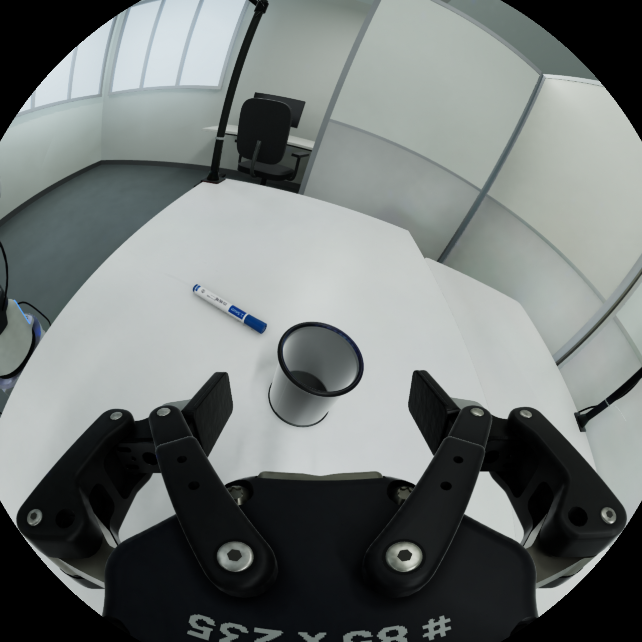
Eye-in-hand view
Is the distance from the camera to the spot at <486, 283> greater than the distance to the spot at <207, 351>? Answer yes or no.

yes

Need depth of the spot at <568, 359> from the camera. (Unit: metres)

about 0.629 meters

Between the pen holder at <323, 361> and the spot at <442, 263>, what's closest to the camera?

the pen holder at <323, 361>

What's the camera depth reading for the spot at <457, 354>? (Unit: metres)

about 0.487 meters

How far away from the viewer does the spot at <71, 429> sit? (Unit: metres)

about 0.177 meters

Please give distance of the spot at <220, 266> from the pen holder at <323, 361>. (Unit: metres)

about 0.283 meters

